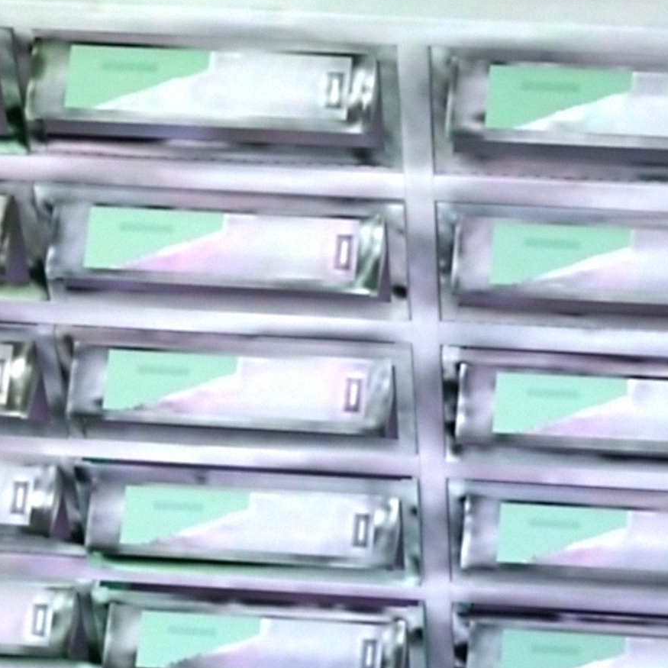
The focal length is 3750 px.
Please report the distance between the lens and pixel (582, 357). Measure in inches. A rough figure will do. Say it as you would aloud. thirty-one inches
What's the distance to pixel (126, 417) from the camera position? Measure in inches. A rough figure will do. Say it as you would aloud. thirty-two inches
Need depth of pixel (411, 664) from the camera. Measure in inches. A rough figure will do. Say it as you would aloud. thirty-four inches
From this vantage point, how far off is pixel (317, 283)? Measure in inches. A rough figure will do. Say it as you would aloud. thirty inches
